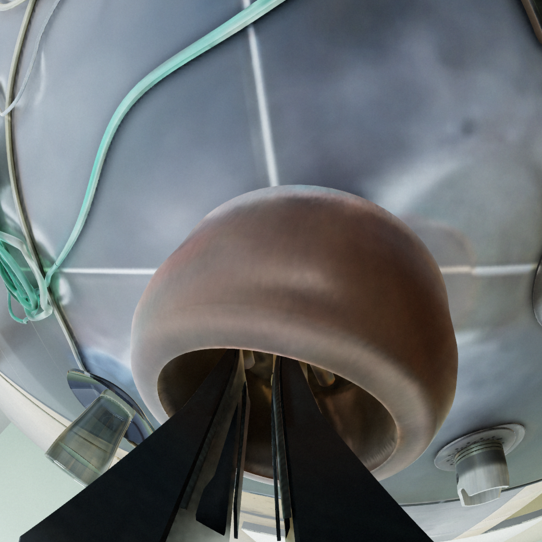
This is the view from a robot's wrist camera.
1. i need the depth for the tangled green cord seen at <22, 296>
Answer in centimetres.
26.4 cm.
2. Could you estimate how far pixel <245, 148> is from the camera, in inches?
5.8 in.
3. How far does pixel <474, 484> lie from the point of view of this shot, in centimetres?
17.0 cm.
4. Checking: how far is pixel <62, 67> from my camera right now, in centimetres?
14.5 cm.
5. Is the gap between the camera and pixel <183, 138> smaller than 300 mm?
Yes.
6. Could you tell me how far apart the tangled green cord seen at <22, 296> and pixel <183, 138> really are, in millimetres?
302 mm.
